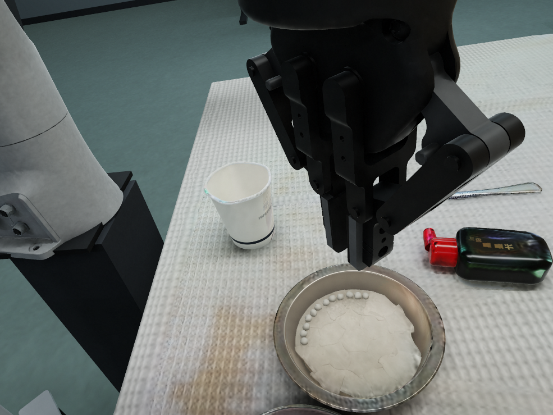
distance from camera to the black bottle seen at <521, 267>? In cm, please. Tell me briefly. Close to 35.7 centimeters.
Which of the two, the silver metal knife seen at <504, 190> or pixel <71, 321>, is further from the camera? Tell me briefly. Pixel <71, 321>.
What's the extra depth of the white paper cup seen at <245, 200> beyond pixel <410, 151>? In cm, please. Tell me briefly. Around 23.7 centimeters deeper.
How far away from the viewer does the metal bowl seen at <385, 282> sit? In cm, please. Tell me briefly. Around 36.2 centimeters.
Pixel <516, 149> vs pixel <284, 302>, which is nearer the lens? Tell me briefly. Pixel <284, 302>, I think.
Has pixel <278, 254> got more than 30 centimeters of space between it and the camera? Yes
